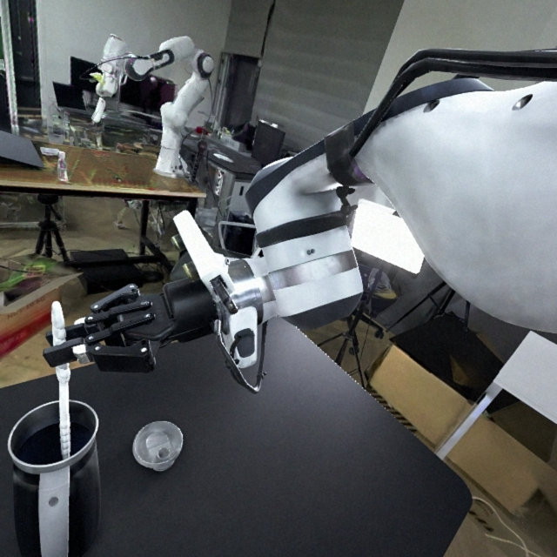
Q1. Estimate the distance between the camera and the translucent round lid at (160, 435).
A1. 61.1 cm

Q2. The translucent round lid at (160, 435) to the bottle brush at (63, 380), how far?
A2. 31.2 cm

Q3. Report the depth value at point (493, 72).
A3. 10.9 cm

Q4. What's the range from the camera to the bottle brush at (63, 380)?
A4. 36.0 cm

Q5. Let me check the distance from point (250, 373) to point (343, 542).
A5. 39.3 cm

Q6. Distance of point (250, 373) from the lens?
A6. 82.9 cm

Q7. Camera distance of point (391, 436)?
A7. 77.8 cm

